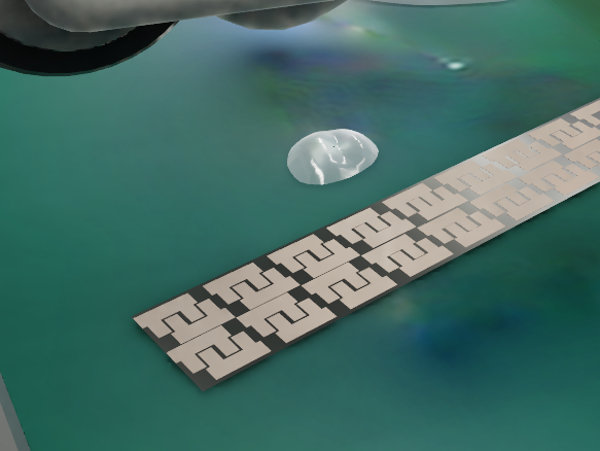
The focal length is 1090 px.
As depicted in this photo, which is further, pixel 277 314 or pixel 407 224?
pixel 407 224

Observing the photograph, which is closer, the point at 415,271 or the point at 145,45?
the point at 145,45

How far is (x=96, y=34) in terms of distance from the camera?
32.3cm

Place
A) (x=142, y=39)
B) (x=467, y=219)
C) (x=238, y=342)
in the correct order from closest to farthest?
(x=142, y=39) < (x=238, y=342) < (x=467, y=219)

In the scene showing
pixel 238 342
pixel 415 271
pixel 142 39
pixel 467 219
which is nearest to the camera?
pixel 142 39

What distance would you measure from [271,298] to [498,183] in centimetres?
15.0

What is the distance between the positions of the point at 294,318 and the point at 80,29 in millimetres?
214

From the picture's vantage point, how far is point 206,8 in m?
0.309

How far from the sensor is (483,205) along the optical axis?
1.815 feet

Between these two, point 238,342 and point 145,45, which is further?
point 238,342

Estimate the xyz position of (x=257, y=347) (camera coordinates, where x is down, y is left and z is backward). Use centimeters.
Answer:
(5.2, 1.8, -46.5)

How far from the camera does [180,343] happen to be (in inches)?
18.29

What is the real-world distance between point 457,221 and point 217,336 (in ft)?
0.471

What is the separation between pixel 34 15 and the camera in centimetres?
31.1

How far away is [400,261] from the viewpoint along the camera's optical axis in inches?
20.24

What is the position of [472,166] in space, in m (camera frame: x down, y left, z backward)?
(-0.032, -0.092, -0.580)

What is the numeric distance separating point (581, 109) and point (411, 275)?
191 mm

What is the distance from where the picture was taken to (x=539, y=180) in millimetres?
573

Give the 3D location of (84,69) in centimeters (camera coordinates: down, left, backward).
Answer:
(-4.8, 6.6, -33.3)

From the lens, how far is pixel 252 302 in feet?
1.599

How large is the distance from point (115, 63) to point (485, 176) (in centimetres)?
28.3

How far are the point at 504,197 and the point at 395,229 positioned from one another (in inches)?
2.61

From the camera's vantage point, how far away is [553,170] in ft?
1.906
